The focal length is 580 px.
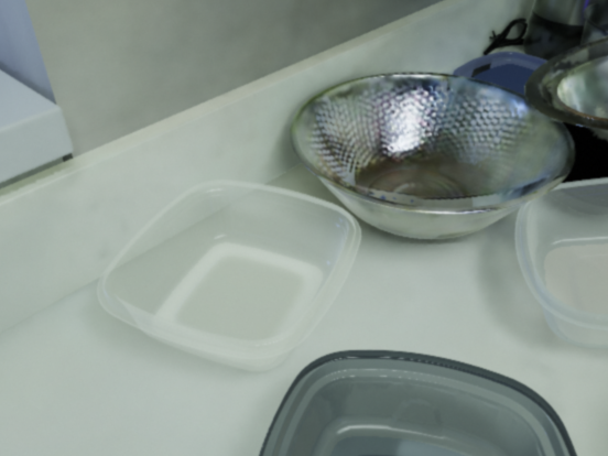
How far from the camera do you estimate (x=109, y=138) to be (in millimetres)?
488

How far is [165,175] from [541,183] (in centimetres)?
33.8

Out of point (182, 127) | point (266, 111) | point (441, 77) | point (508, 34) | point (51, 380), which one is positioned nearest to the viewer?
point (51, 380)

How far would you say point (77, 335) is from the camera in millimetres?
467

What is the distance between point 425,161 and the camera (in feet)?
2.129

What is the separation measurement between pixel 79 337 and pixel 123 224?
104mm

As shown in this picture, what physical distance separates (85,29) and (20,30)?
0.045 metres

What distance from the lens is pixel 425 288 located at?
0.502 m

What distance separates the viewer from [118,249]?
20.43 inches

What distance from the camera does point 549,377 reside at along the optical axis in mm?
428

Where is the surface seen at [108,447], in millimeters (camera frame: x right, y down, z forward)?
(-130, 146, 389)

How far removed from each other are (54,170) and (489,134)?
0.431 meters

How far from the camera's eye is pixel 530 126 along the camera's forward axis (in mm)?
588

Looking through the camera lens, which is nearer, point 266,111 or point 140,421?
point 140,421

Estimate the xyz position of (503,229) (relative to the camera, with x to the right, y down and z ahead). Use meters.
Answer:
(0.193, 0.002, 0.563)

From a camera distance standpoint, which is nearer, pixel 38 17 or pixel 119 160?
pixel 38 17

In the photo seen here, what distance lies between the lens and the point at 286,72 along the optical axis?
0.593 meters
